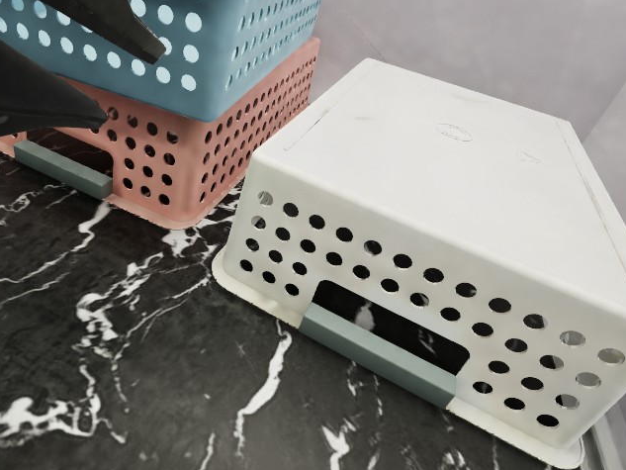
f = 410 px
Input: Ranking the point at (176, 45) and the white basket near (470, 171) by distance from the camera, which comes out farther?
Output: white basket near (470, 171)
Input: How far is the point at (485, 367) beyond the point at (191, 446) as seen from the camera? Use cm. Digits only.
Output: 4.1
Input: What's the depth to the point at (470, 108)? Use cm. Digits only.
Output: 34.7
